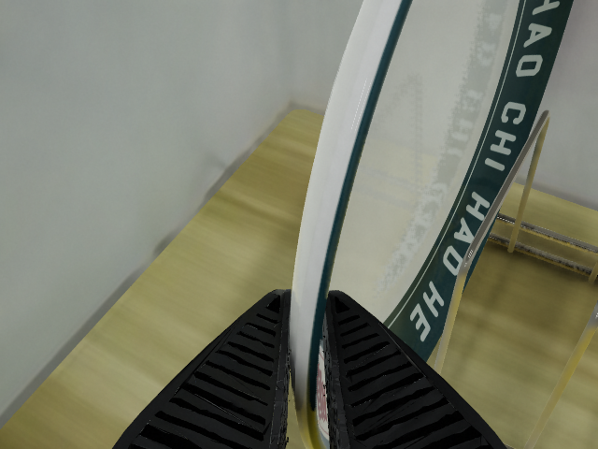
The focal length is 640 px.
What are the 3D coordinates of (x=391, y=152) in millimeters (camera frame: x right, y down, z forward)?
(24, -19, 166)

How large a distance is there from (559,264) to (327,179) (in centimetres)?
22.8

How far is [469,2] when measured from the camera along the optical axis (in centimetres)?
18.0

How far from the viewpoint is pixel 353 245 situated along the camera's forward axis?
6.54 inches

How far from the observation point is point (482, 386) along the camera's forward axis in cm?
26.1

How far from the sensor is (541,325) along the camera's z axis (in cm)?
27.7

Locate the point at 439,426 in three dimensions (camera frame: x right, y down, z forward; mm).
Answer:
(24, 34, 107)

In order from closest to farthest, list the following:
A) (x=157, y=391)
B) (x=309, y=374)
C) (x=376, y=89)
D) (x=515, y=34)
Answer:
(x=376, y=89)
(x=309, y=374)
(x=515, y=34)
(x=157, y=391)

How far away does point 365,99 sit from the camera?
93 mm

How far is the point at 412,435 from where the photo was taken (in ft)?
0.342

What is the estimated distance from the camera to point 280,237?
319mm

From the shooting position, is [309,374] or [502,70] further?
[502,70]

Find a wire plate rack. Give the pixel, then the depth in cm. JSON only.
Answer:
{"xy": [537, 129], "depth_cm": 21.4}

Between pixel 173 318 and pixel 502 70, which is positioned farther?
pixel 173 318

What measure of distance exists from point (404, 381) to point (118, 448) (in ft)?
0.160

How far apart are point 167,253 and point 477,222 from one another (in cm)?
15.0

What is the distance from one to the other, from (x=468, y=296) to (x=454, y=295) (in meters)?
0.103

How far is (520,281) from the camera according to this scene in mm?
292
